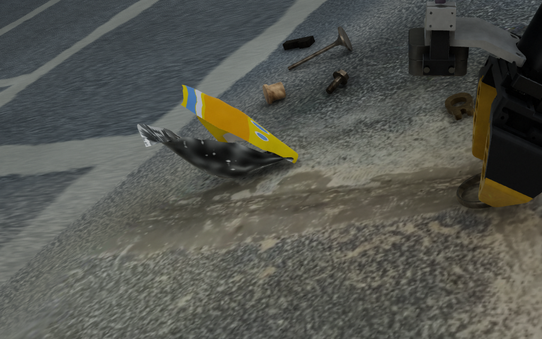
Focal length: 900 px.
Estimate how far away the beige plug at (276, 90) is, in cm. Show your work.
True span ≈ 2.6 cm
Opposite edges: (264, 95), (284, 88)
Span in the image = √((284 − 264)² + (95 − 88)²) = 21 px
Depth = focal length × true span / span in the image = 900 × 2.6 / 21 = 111.4 cm
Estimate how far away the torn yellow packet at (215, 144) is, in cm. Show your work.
True span ≈ 6.8 cm
Opposite edges: (203, 172), (233, 107)
Span in the image = √((233 − 203)² + (172 − 107)²) = 72 px
Depth = focal length × true span / span in the image = 900 × 6.8 / 72 = 85.0 cm
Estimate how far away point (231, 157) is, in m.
0.842
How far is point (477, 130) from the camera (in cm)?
70.4
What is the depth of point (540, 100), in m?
0.595
